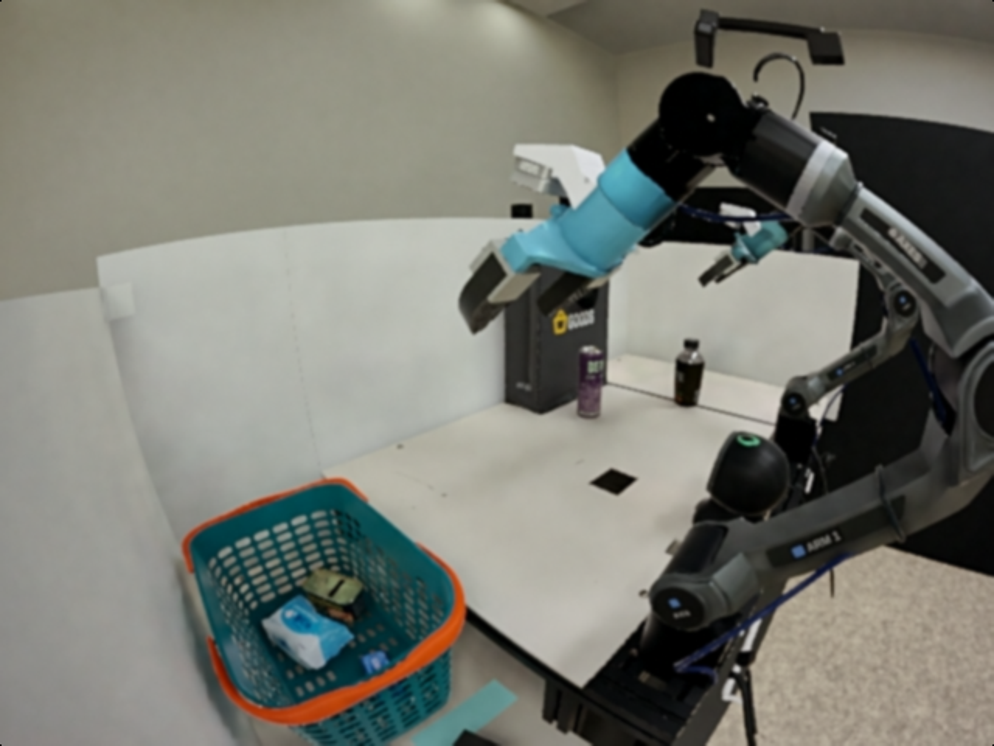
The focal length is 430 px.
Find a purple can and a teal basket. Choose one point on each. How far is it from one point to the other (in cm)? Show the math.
Purple can: at (589, 390), depth ≈ 91.6 cm
Teal basket: at (350, 689), depth ≈ 28.1 cm
Gap in the image plane ≈ 40.1 cm
Depth gap = 91.6 - 28.1 = 63.5 cm
Straight-line distance = sqrt(gap in the image plane^2 + depth gap^2) = sqrt(40.1^2 + 63.5^2) = 75.1 cm
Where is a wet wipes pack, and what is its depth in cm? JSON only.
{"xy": [312, 644], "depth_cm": 46.3}
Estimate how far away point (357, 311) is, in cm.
74.2
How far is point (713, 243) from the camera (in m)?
1.395
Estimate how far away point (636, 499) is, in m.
0.634
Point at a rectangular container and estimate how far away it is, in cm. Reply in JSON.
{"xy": [330, 589], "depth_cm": 57.2}
